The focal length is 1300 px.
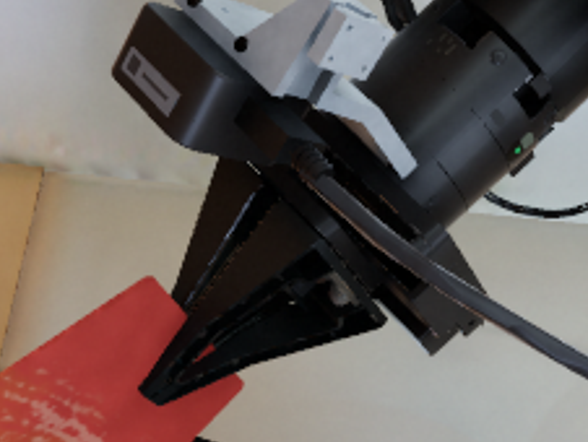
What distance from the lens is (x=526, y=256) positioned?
1.047 metres

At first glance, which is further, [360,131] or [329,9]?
[360,131]

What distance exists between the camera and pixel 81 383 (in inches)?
15.65

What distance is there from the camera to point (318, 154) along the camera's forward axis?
34.0cm

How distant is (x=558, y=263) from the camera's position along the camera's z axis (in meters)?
1.044

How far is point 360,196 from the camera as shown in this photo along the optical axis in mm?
393

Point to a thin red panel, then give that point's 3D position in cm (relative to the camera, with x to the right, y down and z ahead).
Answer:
(87, 412), at (-6.6, 6.1, 40.9)

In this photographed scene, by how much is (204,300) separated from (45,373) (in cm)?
5.5

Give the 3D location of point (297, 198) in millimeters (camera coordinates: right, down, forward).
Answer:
(1, -7, 392)

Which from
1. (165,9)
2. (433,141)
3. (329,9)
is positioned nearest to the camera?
(329,9)

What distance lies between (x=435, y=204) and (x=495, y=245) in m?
0.659

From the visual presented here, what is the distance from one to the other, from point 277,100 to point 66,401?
0.389 ft

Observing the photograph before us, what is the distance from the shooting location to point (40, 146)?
3.447 feet

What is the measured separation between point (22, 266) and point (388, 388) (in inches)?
11.60

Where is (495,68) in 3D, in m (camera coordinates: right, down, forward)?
(0.060, -0.045, 0.399)

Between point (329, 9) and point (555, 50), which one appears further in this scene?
point (555, 50)

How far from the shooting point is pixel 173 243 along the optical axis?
1.021 m

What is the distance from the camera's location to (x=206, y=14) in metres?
0.358
